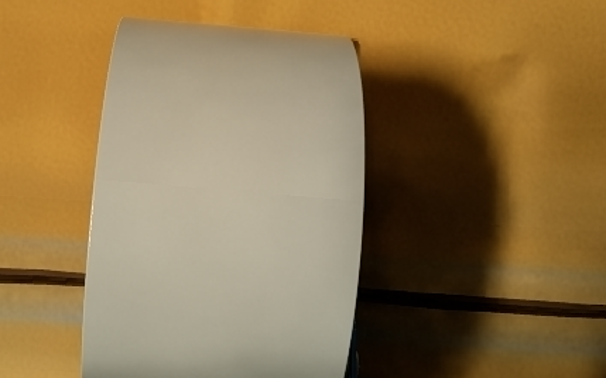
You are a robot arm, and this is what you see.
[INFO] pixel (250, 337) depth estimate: 18.4 cm.
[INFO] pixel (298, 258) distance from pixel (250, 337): 1.7 cm.
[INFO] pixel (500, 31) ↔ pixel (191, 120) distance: 12.3 cm.
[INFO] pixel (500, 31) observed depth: 27.7 cm.
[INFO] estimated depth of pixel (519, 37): 27.8 cm.
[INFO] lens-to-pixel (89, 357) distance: 18.4 cm.
